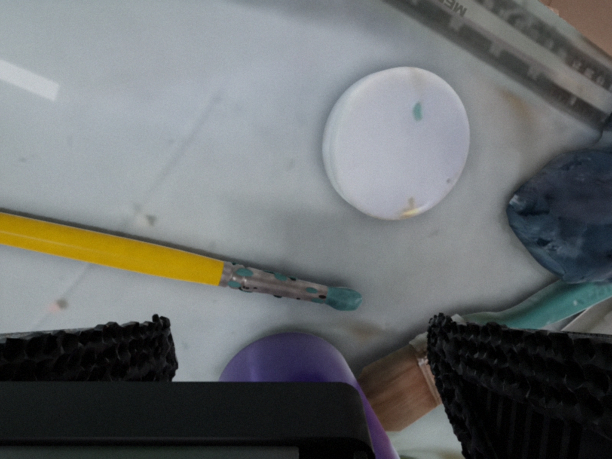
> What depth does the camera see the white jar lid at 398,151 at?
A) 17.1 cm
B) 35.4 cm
A
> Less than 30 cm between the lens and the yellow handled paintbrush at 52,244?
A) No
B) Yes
B
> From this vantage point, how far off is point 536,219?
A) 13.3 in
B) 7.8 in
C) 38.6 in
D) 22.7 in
B
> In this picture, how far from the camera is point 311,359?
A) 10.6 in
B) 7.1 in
B
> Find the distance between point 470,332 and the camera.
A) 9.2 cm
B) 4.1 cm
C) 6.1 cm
A
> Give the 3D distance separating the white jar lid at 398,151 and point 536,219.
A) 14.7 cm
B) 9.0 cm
B
